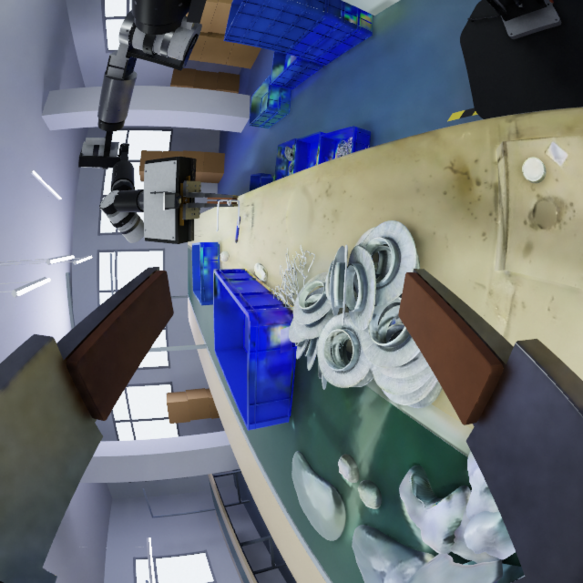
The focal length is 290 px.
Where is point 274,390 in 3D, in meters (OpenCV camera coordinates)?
(-0.048, 0.279, 0.792)

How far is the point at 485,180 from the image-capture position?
28.0 cm

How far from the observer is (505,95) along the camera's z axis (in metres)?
0.491

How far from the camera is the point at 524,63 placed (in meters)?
0.405

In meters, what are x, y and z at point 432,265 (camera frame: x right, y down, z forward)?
(0.196, -0.036, 0.373)

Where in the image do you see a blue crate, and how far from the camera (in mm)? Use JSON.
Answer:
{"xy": [269, 372], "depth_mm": 767}

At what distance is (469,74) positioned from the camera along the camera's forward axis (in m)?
0.568

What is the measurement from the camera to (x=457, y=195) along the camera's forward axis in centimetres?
32.2

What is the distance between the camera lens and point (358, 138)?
4.753 feet

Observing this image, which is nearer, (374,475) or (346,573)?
(374,475)

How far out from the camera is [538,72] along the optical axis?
0.380m

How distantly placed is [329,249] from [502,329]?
0.406 metres

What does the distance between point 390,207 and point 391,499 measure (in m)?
0.532

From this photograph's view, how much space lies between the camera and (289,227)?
0.809 m

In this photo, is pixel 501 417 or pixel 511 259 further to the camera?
pixel 511 259

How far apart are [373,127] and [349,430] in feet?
5.097

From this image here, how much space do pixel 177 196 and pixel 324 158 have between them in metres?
1.631

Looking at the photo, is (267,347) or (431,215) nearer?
(431,215)

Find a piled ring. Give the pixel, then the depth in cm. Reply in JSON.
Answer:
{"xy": [317, 309], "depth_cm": 58.0}
